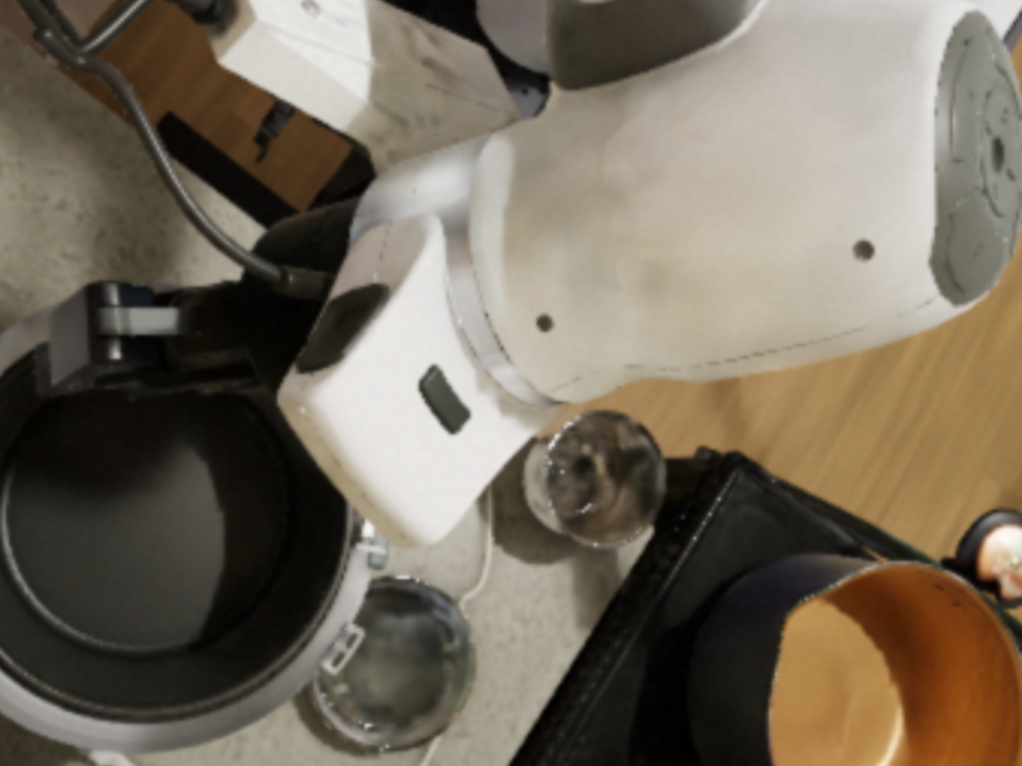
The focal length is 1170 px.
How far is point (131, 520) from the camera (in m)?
0.802
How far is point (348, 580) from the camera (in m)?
0.714
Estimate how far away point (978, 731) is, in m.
0.930
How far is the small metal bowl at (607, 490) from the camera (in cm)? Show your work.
Physical span ≈ 11.1 cm
Opposite edges: (525, 479), (665, 479)
Apparent span = 665 − 525 = 140 px
Distance = focal length × physical span / apparent span = 1170 × 11.1 / 140 = 92.8 cm
